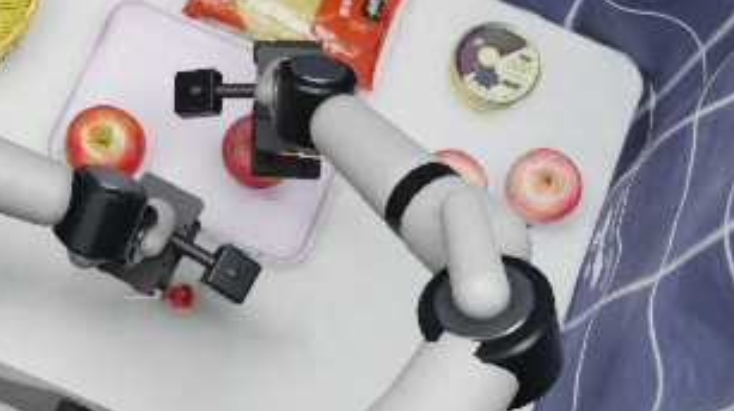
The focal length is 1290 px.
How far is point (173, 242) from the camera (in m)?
1.16
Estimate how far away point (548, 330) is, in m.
0.81
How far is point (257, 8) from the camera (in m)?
1.41
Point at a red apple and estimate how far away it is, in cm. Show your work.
Location: (527, 192)
Edge pixels: (516, 160), (568, 212)
Size in the image = sqrt((568 - 516)^2 + (212 - 160)^2) = 74 px
Real size: about 7.7 cm
Distance = focal length * real size / size in the image = 1290 * 7.7 / 74 = 134.2 cm
